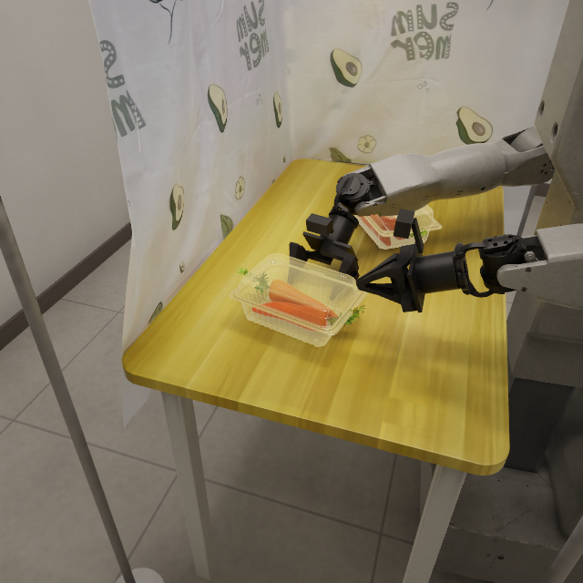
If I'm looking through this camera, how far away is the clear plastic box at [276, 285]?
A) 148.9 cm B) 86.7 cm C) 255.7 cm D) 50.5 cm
B
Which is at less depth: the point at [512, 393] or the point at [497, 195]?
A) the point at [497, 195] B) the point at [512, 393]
B
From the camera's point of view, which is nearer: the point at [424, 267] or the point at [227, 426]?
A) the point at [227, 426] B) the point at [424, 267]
B
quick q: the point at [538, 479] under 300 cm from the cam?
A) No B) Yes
B
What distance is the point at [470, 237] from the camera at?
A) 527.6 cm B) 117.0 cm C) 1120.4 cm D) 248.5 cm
B
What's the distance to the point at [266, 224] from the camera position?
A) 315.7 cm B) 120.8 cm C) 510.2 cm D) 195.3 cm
B
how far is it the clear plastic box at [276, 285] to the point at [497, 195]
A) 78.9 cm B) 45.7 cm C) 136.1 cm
A
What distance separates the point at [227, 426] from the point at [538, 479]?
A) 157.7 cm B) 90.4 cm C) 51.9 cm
B
